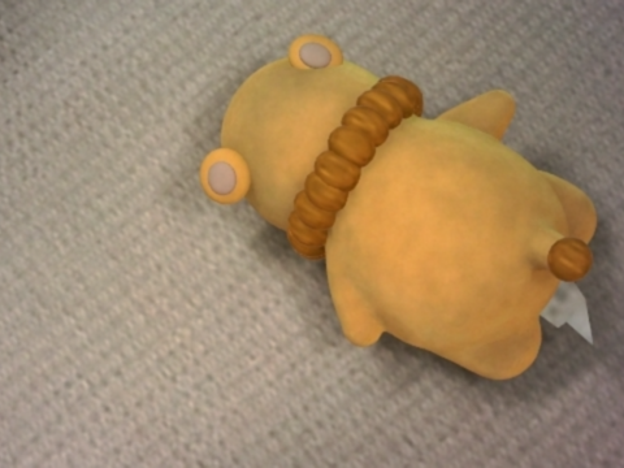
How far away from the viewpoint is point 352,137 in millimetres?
777

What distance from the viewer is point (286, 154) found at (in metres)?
0.791

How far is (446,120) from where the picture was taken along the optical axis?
2.662ft

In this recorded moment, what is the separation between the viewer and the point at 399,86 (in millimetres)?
799

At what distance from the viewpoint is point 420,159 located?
30.36 inches

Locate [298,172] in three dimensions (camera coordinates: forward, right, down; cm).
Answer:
(79.1, -0.7, -3.1)

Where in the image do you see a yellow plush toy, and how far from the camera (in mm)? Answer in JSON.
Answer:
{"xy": [421, 258], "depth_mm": 760}

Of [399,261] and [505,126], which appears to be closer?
[399,261]

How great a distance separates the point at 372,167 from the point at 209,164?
88 millimetres

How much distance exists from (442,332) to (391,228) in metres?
0.060

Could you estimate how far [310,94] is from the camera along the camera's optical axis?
0.796 metres

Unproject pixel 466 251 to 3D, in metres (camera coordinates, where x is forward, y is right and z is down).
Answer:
(0.758, 0.075, 0.009)

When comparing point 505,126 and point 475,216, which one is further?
point 505,126

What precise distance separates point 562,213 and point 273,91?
6.28 inches

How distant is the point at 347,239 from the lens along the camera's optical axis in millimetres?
783

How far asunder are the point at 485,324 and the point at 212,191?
0.157 meters

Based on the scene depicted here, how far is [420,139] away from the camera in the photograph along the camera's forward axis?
2.561 ft
